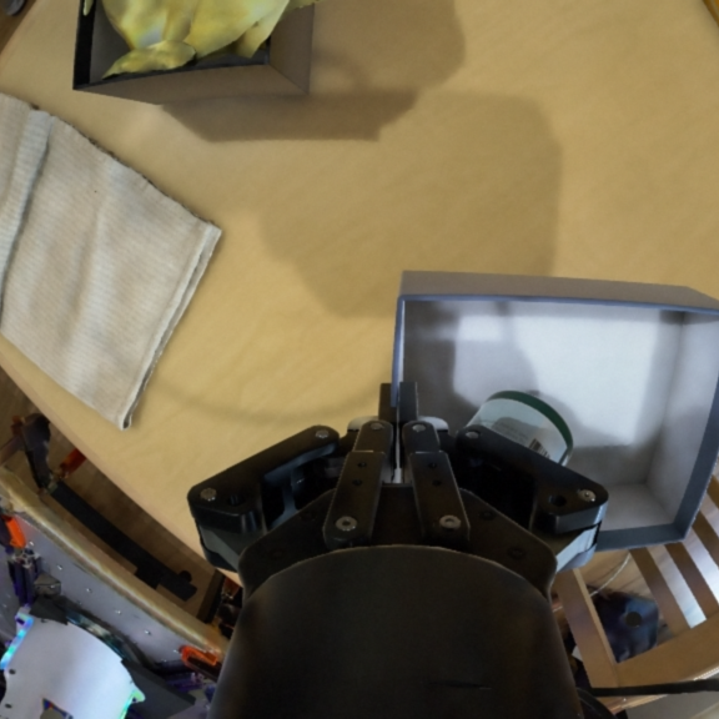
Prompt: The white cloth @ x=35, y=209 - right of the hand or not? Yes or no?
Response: No.

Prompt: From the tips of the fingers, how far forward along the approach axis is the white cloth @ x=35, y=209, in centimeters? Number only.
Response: 15.3

